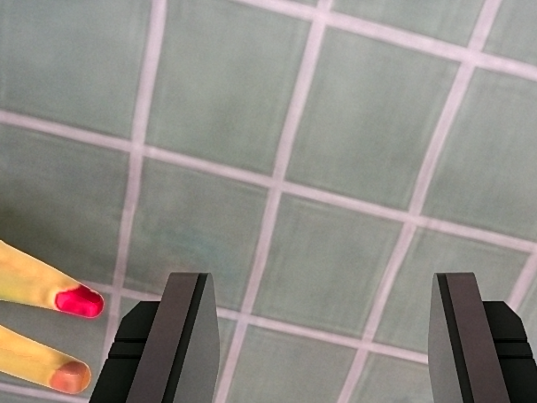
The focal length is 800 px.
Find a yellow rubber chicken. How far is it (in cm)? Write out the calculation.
Location: (23, 270)
Edge pixels: (35, 306), (55, 268)
Size in the image = sqrt((55 - 35)**2 + (306 - 268)**2) = 43 px
Real size ~ 1.1 cm
Distance = focal length * real size / size in the image = 800 * 1.1 / 43 = 20.5 cm
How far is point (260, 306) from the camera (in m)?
0.24
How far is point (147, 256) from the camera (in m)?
0.23
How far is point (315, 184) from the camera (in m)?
0.22
